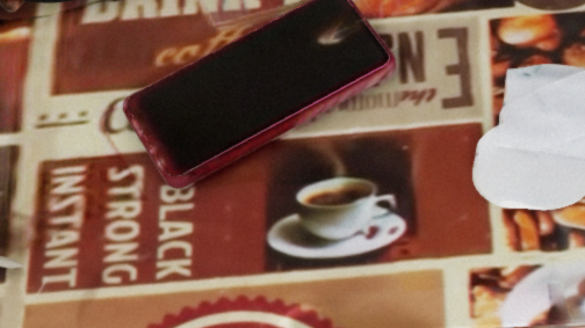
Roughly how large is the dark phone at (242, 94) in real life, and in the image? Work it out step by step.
Actual size ≈ 16.0 cm
Edges: (145, 147), (370, 25)
Apparent size = sqrt((370 - 145)^2 + (147 - 25)^2) = 256 px
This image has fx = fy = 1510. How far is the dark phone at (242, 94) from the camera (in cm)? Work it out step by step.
Distance from the camera = focal length * actual size / apparent size = 1510 * 16.0 / 256 = 94.4 cm
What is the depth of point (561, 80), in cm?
92.2
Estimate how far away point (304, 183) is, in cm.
91.2
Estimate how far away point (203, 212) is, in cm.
91.0
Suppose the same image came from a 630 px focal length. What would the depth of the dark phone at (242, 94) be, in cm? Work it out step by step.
Distance from the camera = focal length * actual size / apparent size = 630 * 16.0 / 256 = 39.4 cm
